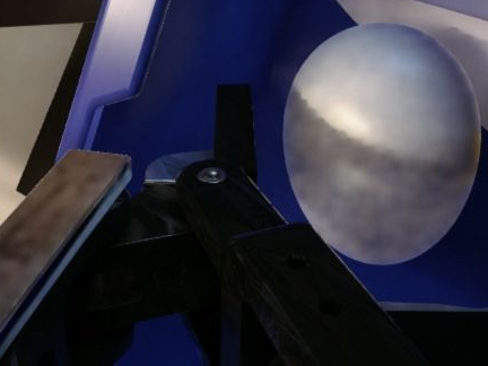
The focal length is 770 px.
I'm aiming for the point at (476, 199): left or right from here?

Right

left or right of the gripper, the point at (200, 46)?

Left

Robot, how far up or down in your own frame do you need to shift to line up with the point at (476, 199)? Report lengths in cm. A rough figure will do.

Down by 3 centimetres

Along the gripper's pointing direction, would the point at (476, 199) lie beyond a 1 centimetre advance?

Yes

